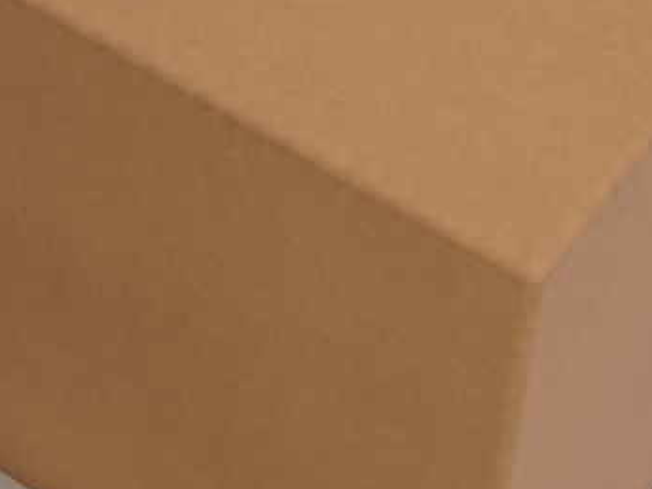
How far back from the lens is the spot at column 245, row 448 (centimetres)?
about 65.7 cm

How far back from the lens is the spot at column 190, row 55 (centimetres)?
about 54.3 cm

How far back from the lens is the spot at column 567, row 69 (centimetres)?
about 54.2 cm

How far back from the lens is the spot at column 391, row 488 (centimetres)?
about 61.8 cm

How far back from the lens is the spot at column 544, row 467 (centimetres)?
about 60.9 cm

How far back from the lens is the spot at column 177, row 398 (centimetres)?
about 66.2 cm

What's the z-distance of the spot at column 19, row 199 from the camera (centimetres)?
about 63.4 cm

